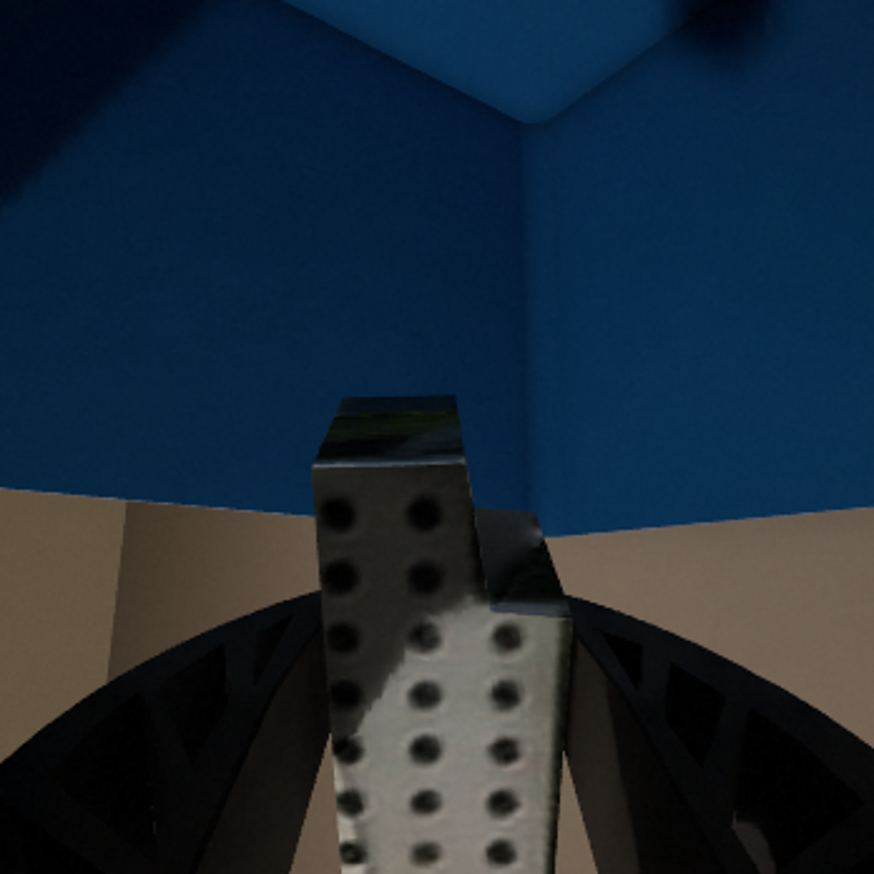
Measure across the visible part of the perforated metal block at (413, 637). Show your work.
True size ≈ 3.1 cm
Edge pixels: (324, 644), (572, 626)
Apparent size = sqrt((572 - 324)^2 + (644 - 626)^2) = 249 px
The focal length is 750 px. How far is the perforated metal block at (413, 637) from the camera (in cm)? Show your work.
Depth = focal length * true size / apparent size = 750 * 3.1 / 249 = 9.3 cm
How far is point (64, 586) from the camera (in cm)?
136.8
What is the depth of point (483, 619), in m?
0.091
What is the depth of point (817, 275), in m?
0.318
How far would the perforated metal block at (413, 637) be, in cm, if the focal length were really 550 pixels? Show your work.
Depth = focal length * true size / apparent size = 550 * 3.1 / 249 = 6.8 cm
